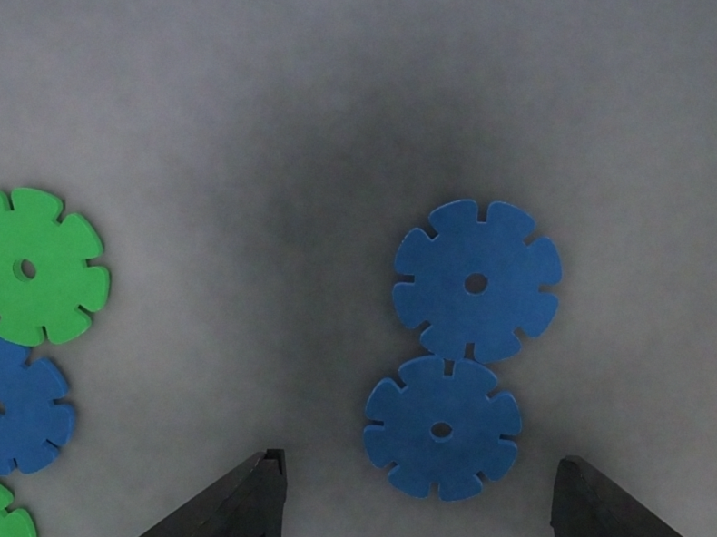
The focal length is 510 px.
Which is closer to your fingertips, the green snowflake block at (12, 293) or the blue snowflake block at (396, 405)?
My pick is the blue snowflake block.

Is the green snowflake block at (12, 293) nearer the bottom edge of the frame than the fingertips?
No.

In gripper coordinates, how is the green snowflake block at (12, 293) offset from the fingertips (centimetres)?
Move the gripper 8.4 cm left, 2.8 cm up and 1.8 cm forward.

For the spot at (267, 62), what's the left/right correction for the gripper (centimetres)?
Should be 2.9 cm left.

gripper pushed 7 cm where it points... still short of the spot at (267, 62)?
no

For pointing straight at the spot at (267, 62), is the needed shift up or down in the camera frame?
Up, as the camera sees it.

